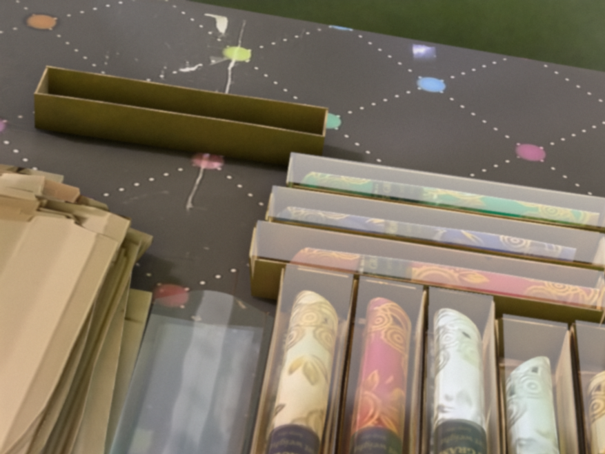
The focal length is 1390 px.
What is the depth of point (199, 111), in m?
0.614
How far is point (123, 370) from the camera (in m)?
0.485
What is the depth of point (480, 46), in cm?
81.6
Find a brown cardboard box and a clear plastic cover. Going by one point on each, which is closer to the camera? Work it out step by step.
Brown cardboard box: at (88, 112), depth ≈ 59.2 cm
Clear plastic cover: at (197, 391), depth ≈ 46.8 cm
Comparison: 46.8 < 59.2
Closer to the camera: clear plastic cover
